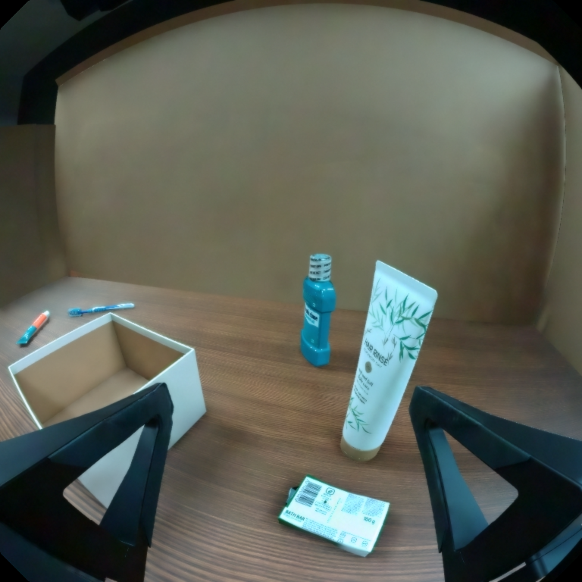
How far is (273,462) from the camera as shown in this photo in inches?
9.98

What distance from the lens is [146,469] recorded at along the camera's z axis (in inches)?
2.66

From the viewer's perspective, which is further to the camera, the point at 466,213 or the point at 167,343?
the point at 466,213

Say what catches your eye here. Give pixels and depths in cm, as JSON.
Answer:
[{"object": "blue mouthwash bottle", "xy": [326, 299], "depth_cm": 37.2}, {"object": "white tube", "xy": [385, 375], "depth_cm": 20.2}]

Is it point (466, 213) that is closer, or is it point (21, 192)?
point (466, 213)

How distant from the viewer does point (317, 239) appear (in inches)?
22.73

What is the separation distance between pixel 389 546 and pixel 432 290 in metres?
0.23

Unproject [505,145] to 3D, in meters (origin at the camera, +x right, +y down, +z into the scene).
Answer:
(0.480, -0.325, 0.407)

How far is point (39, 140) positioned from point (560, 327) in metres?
1.66

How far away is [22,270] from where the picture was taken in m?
0.60

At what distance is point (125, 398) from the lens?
0.229 ft

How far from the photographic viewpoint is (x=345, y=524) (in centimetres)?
16.3

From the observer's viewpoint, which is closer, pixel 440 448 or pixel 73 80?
pixel 440 448

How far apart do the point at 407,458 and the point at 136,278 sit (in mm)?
802

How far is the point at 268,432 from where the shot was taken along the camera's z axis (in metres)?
0.29

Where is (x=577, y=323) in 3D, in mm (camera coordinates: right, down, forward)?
(644, 74, 357)

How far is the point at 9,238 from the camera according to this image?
0.53 metres

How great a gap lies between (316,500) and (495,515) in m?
0.20
